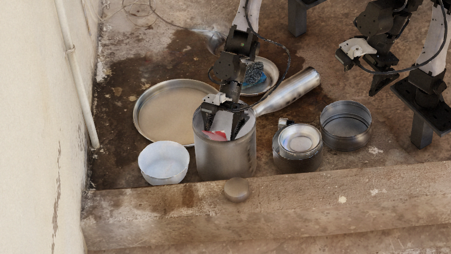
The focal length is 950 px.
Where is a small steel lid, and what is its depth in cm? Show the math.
Position in the image: (236, 191)
Endpoints: (236, 177), (236, 203)
Size in the image = 203 - 177 = 26 px
Physical size: about 7.0 cm
Distance from the camera = focal length * physical size / size in the image = 950 * 7.0 / 26 = 255.8 cm
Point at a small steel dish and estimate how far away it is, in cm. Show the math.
Position in the image: (308, 139)
Endpoints: (278, 144), (320, 134)
Size in the image = sqrt((320 - 278)^2 + (144 - 134)^2) = 43 px
Physical size: about 12.0 cm
Distance from the camera = focal length * physical size / size in the image = 950 * 12.0 / 43 = 265.1 cm
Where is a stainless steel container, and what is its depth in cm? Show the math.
Position in the image: (345, 135)
Endpoints: (320, 126), (371, 126)
Size in the image = 371 - 320 = 51 px
Physical size: about 14.3 cm
Distance from the camera = focal length * physical size / size in the image = 950 * 14.3 / 51 = 266.4 cm
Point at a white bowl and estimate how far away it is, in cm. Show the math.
Position in the image: (162, 155)
Endpoints: (137, 162), (188, 162)
Size in the image = 188 - 137 = 51 px
Physical size: about 14.3 cm
Distance from the camera = focal length * physical size / size in the image = 950 * 14.3 / 51 = 266.4 cm
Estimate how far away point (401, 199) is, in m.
2.435
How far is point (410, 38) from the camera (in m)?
2.951
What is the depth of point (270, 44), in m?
3.013
